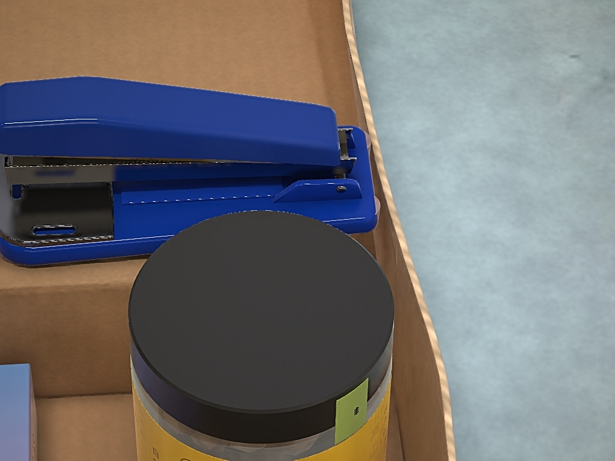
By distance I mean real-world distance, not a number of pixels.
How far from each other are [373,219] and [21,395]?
0.137m

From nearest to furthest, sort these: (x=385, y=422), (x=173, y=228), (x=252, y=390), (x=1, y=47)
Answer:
(x=252, y=390), (x=385, y=422), (x=173, y=228), (x=1, y=47)

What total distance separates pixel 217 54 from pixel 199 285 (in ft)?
0.826

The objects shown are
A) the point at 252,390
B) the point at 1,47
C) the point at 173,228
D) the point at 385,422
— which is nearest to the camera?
the point at 252,390

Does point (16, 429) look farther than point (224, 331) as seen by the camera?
Yes

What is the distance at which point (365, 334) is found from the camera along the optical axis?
2.160 feet

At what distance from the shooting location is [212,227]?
68.8cm

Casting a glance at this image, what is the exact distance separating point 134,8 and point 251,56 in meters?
0.060

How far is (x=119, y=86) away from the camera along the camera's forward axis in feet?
2.387

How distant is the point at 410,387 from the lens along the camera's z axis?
2.441 feet

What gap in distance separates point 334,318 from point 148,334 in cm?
5.8

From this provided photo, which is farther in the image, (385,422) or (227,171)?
(227,171)

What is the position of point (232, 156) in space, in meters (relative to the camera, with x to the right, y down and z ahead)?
(-0.026, -0.025, 0.731)

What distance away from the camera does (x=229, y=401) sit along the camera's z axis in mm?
639

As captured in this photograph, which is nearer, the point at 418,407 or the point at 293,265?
the point at 293,265

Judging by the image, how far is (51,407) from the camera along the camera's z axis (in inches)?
30.57

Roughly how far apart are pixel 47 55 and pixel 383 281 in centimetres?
28.2

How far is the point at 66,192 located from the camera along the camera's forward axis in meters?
0.749

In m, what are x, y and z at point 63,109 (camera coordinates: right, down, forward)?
(-0.083, -0.041, 0.716)

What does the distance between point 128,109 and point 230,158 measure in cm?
4.0

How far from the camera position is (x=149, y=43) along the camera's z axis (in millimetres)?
909

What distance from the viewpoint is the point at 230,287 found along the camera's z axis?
67.0cm

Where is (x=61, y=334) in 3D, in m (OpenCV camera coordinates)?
(-0.087, 0.037, 0.752)
